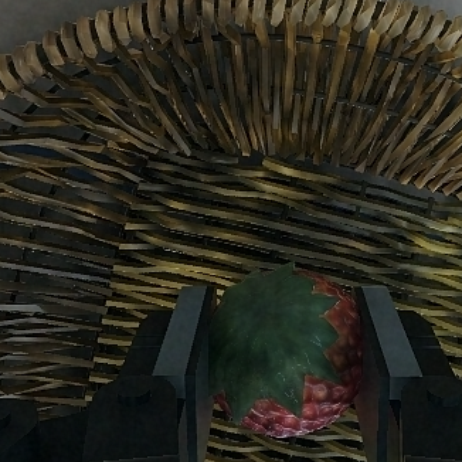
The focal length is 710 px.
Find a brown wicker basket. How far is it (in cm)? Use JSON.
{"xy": [302, 136], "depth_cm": 17.1}
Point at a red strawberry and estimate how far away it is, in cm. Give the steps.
Pixel: (262, 352)
Endpoints: (285, 263), (285, 437)
Size in the image = 437 - 263 = 174 px
Physical size ≈ 3.1 cm
Distance from the camera = focal length * physical size / size in the image = 710 * 3.1 / 174 = 12.6 cm
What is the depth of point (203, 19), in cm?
13.3
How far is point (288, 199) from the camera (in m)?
0.18
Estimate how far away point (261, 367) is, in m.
0.12
